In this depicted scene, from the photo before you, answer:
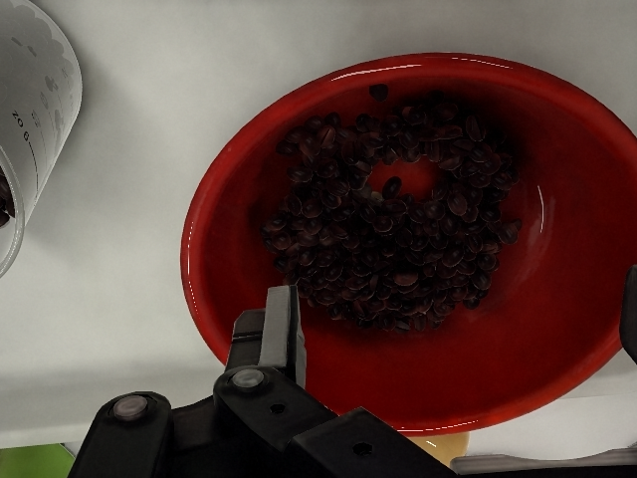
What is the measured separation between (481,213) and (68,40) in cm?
16.6

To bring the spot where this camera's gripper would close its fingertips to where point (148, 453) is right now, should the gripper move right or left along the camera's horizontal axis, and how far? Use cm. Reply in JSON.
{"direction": "left", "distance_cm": 5.7}

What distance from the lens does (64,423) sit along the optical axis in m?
0.328

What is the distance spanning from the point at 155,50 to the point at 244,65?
0.032 metres

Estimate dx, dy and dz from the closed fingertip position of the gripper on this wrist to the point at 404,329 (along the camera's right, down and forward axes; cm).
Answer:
(0.5, 2.5, 13.0)

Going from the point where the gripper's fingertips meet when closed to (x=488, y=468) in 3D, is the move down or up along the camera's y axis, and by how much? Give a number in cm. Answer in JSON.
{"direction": "down", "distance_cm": 1.7}

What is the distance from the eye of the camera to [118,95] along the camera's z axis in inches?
10.02

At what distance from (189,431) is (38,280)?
0.226 m

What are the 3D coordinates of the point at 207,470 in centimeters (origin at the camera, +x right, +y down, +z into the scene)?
(-1.8, 3.7, 10.7)

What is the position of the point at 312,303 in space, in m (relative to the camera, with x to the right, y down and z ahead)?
(-0.003, 0.028, 0.291)

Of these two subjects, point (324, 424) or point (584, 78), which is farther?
point (584, 78)

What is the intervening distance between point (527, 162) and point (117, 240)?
0.570 ft

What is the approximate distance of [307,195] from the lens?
0.267m

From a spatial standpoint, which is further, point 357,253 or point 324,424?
point 357,253

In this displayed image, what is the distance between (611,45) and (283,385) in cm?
19.4

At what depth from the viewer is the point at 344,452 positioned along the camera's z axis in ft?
0.285

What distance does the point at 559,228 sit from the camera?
0.878ft

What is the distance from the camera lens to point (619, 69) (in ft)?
0.807

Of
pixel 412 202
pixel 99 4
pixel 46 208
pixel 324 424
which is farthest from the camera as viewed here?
pixel 46 208

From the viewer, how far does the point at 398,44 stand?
242 mm

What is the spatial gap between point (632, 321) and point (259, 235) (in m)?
0.154

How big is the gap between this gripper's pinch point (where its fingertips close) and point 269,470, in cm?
7.2

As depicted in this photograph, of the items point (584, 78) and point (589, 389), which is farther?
point (589, 389)

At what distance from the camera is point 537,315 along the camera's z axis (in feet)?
0.908

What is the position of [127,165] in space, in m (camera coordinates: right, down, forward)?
(-0.077, -0.030, 0.272)

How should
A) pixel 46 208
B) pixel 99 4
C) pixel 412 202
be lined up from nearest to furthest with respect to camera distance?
pixel 99 4, pixel 412 202, pixel 46 208

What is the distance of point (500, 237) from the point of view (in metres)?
0.265
